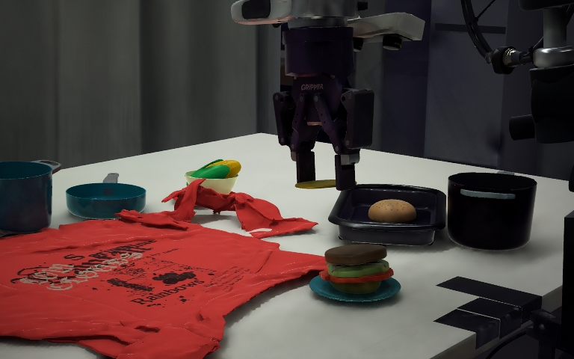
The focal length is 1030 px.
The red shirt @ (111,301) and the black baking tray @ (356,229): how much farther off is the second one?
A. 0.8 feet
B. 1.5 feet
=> A
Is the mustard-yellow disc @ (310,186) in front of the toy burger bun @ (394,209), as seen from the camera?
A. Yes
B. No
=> A
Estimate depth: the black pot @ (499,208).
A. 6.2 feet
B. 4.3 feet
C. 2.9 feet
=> B
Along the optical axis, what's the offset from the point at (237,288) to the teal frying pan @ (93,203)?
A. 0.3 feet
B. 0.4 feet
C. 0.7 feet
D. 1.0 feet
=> D
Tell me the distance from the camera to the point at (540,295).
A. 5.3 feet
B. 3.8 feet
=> B
